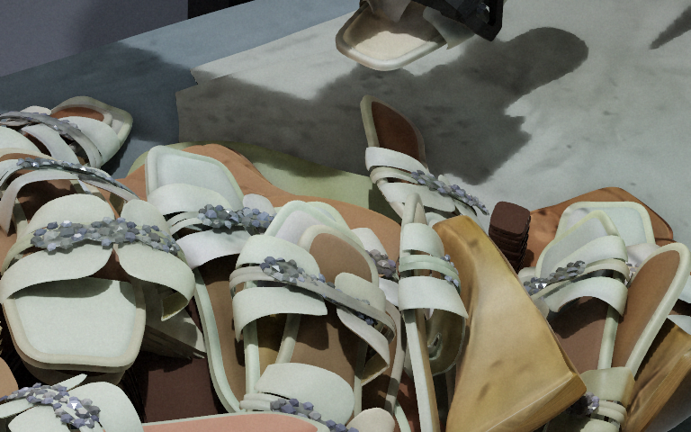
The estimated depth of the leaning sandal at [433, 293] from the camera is 1.33 metres.
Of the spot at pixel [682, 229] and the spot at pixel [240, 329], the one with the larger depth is the spot at pixel [682, 229].
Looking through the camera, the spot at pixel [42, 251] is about 1.25 metres away.
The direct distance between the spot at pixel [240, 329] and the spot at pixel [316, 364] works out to 0.05 metres.
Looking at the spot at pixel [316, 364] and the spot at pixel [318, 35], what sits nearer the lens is the spot at pixel [316, 364].
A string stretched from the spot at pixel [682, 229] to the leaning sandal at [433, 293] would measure 0.42 metres.
